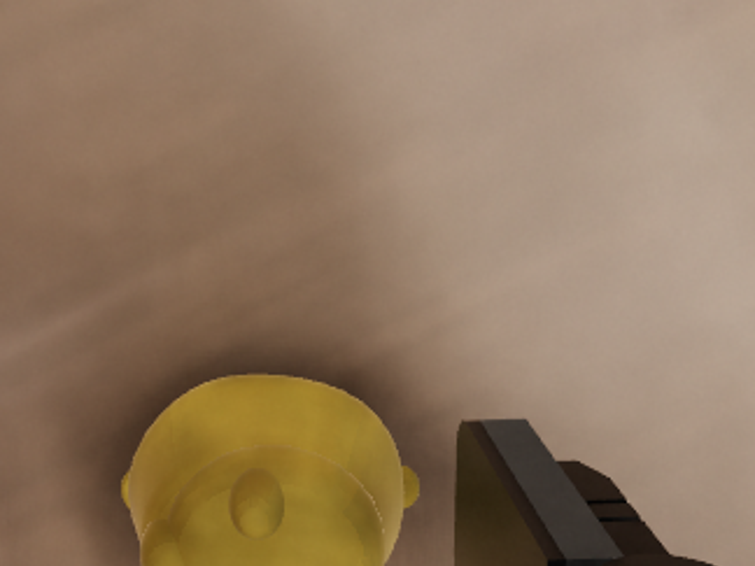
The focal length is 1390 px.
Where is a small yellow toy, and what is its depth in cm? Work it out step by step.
Pixel: (234, 539)
Edge pixels: (140, 541), (396, 541)
Span in pixels = 396 − 140 = 256 px
Physical span ≈ 3.0 cm
Distance from the camera = focal length × physical span / span in pixels = 1390 × 3.0 / 256 = 16.3 cm
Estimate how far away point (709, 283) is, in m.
0.179
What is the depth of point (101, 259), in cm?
18.0
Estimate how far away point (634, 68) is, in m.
0.176
